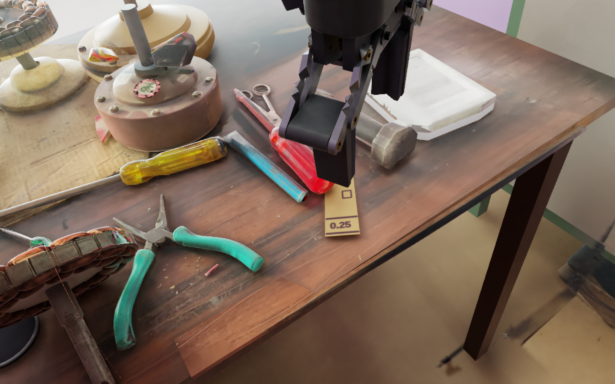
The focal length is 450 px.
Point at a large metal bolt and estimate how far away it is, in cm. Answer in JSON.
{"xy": [385, 137], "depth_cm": 44.3}
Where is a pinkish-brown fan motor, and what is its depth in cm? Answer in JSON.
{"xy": [177, 109], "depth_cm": 49.2}
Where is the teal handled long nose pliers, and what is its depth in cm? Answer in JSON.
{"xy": [186, 236], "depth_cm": 41.7}
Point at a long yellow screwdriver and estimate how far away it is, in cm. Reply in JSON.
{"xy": [191, 156], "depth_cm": 49.3}
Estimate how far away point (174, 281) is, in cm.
40.2
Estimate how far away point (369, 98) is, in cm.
54.9
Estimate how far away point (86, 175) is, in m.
0.51
